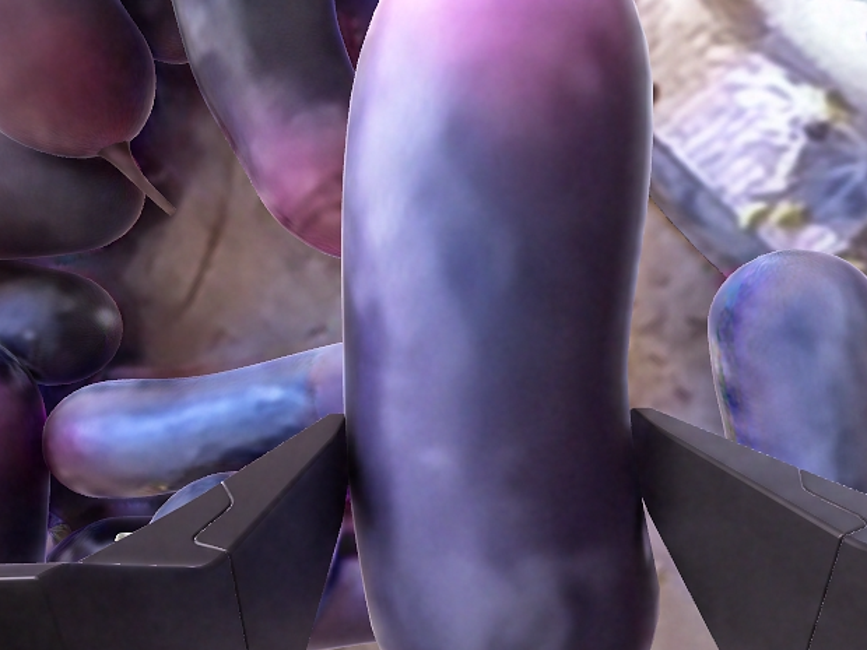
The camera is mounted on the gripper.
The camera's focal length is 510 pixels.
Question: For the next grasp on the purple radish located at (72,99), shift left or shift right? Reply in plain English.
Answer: In the photo, the purple radish located at (72,99) is found to the left of the gripper.

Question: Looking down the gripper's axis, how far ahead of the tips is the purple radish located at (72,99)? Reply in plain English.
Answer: Looking down the gripper's axis, the fingertips are behind the purple radish located at (72,99) by 108 mm.

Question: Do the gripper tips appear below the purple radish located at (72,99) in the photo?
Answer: Yes.

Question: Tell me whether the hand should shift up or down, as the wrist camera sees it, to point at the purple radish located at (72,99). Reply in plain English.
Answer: In the camera picture, the jaws need to travel toward the purple radish located at (72,99) by going up.

